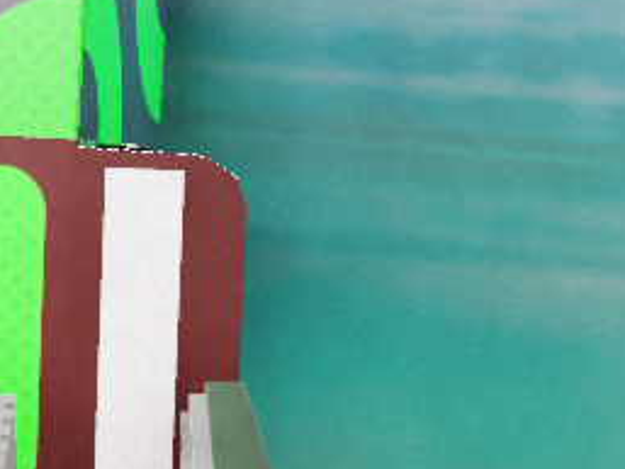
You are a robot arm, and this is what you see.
**Let me know the depth of the surface at (404, 351). I need it in cm. Just the number.**
28.1

**Which is the closer of the two, the surface at (324, 351) or the surface at (18, 200)?**
surface at (18, 200)

**Measure how far the surface at (324, 351) and the surface at (195, 266) are from each other. I need it in cm. Just the number.**
5.4

**Does the surface at (83, 360) sit beyond the 15 cm mark from the camera?**
yep

**Is the surface at (100, 394) more than 10 cm from where the picture was taken?**
yep

**What's the distance to the surface at (44, 139) from the camera position in cm? Just the number.**
22.9

